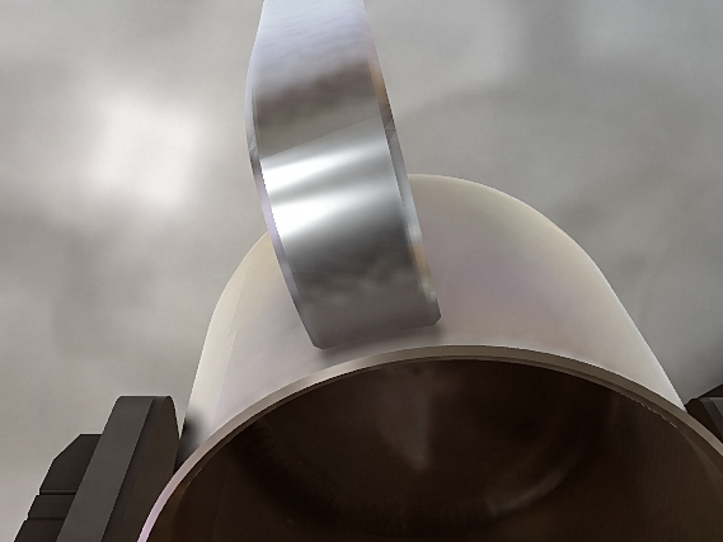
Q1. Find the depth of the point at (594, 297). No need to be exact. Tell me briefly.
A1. 10 cm, roughly.

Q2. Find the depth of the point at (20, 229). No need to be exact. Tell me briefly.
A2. 20 cm, roughly.

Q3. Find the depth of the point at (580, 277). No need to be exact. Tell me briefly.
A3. 11 cm, roughly.

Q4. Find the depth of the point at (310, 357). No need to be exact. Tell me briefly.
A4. 8 cm, roughly.

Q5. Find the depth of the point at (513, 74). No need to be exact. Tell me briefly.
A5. 19 cm, roughly.

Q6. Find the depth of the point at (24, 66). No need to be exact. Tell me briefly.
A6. 19 cm, roughly.

